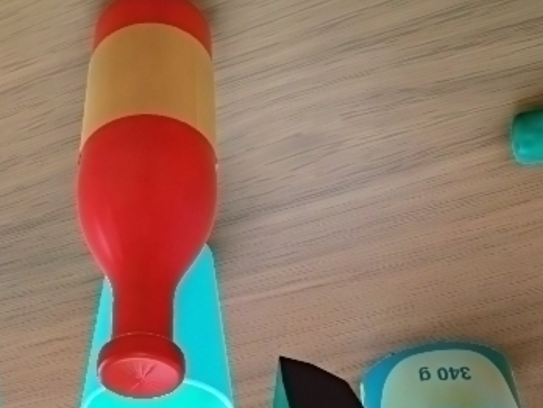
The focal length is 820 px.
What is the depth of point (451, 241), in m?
0.289
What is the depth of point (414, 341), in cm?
33.9
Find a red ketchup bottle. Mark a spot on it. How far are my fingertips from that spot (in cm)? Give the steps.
Where the fingertips would meet: pixel (135, 403), depth ≈ 15.2 cm
Red ketchup bottle: pixel (128, 182), depth ≈ 17.0 cm
Forward = object depth - fingertip depth = 17.0 - 15.2 = 1.8 cm
Right of the fingertips ≈ -0.2 cm
Down from the fingertips ≈ -4.3 cm
Distance = √(forward² + right² + down²) = √(1.8² + (-0.2)² + (-4.3)²) = 4.7 cm
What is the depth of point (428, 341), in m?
0.339
